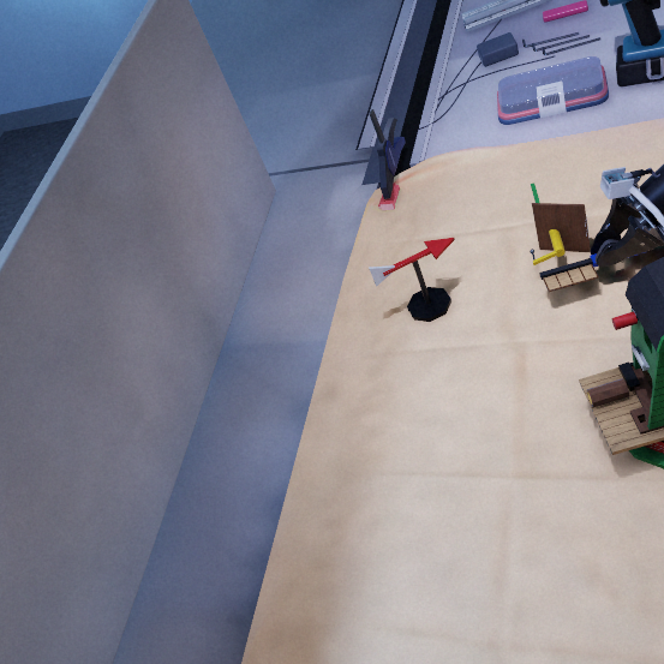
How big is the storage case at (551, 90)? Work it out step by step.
Physical size: about 18.9 cm
Edge pixels: (497, 103), (606, 78)
Size in the image = sqrt((606 - 497)^2 + (103 - 78)^2) = 112 px
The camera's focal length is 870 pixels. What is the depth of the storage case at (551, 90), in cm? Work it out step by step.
Distance = focal length * physical size / size in the image = 870 * 18.9 / 112 = 146.8 cm
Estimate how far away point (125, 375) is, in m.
1.19
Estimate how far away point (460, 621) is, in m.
1.01
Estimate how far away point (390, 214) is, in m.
1.52
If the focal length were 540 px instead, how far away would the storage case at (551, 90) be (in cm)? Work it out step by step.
Distance = focal length * physical size / size in the image = 540 * 18.9 / 112 = 91.1 cm
